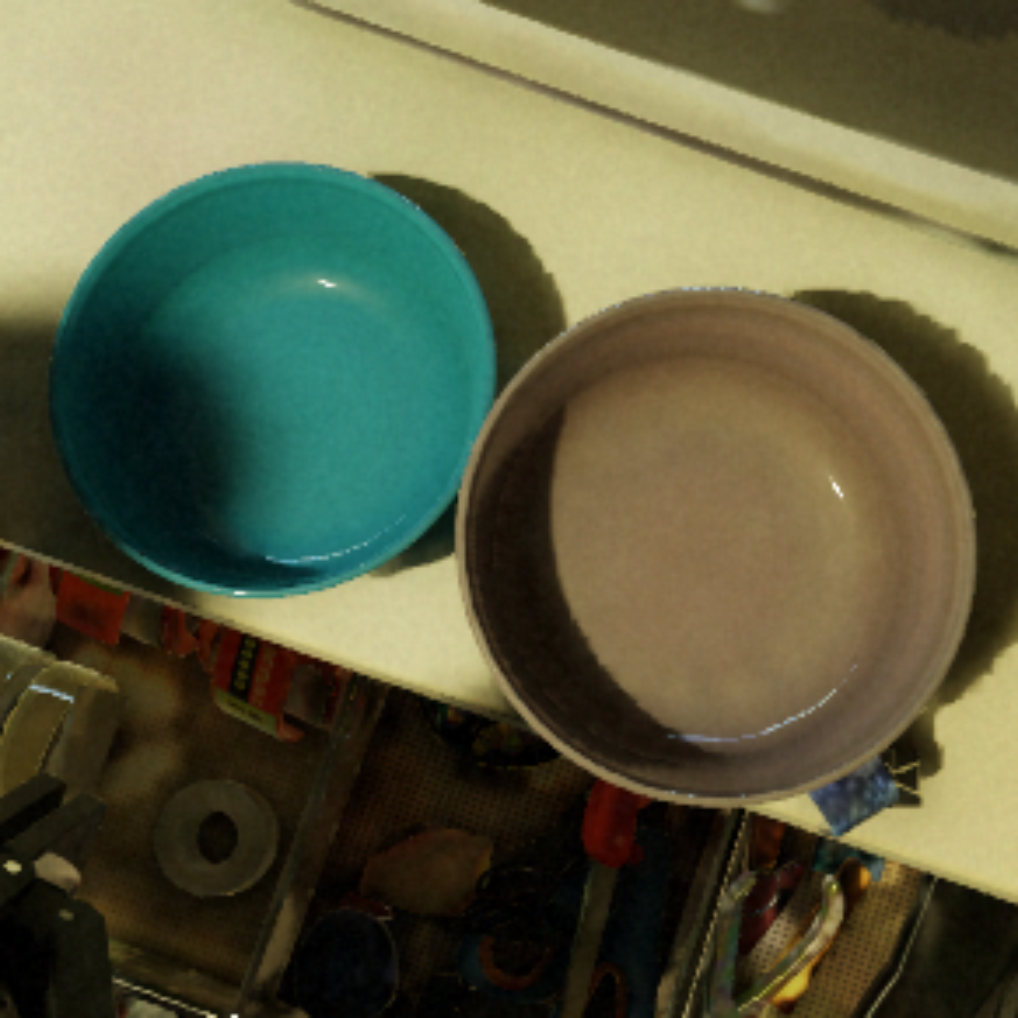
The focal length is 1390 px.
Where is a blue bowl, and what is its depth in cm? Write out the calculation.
Position in the image: (299, 327)
Endpoints: (48, 379), (495, 379)
Size in pixels = 495 - 48 = 447 px
Real size ≈ 11.7 cm
Depth = focal length × real size / size in pixels = 1390 × 11.7 / 447 = 36.4 cm
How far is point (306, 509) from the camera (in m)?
0.389
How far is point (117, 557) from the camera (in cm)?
39.6
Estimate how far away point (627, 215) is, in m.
0.404
